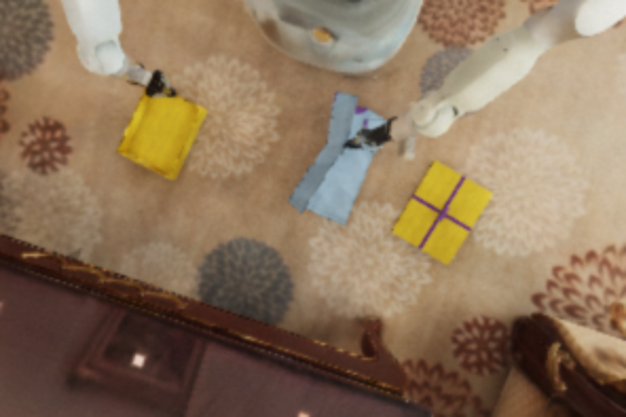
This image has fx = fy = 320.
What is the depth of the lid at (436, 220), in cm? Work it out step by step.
Real span ≈ 29.9 cm
Endpoints: (419, 249), (463, 177)
Span in pixels = √((463 - 419)² + (249 - 177)²) = 84 px
Distance = focal length × real span / span in pixels = 320 × 29.9 / 84 = 113.9 cm
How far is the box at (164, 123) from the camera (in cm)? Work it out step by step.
Real span ≈ 29.5 cm
Endpoints: (143, 166), (179, 95)
Span in pixels = √((179 - 143)² + (166 - 95)²) = 80 px
Distance = focal length × real span / span in pixels = 320 × 29.5 / 80 = 118.0 cm
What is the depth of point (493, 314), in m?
1.16
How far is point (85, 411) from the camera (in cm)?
71.8
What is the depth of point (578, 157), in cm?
112.3
